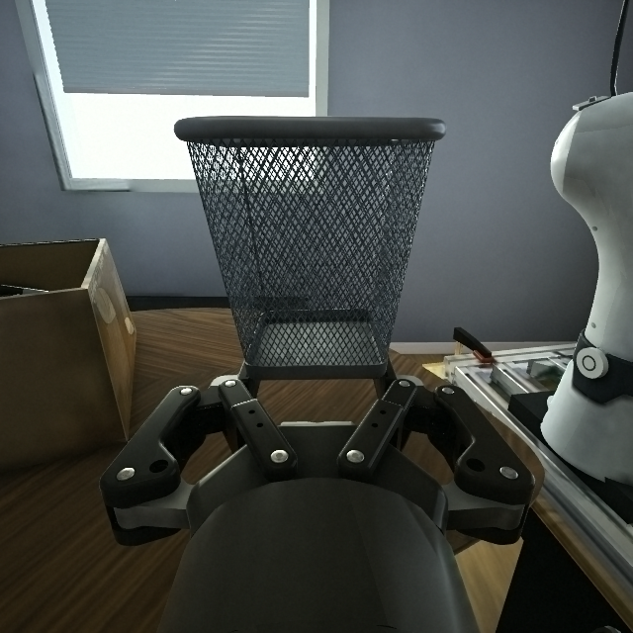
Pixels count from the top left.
Q1. Pixel 154,607 is less than 3.2 inches from camera, true? Return a boolean.
A1. false

Q2. How far away does the gray bin seen at 311,335 sit from the point where this was shot? (in inches)
A2. around 8.6 inches

Q3. Tell me the distance from the viewpoint to pixel 123,395. (in inches)
A3. around 10.0 inches

Q4. How far back from the lens is pixel 338,608? (in inches)
A4. around 2.5 inches

Q5. the camera and pixel 406,582 less than 6.8 inches apart? Return a boolean.
A5. true

Q6. Please give distance of the gray bin seen at 311,335 from pixel 154,607. (in inches)
A6. around 5.7 inches

Q7. What's the camera's distance to pixel 352,369? (in inches)
A7. around 6.8 inches

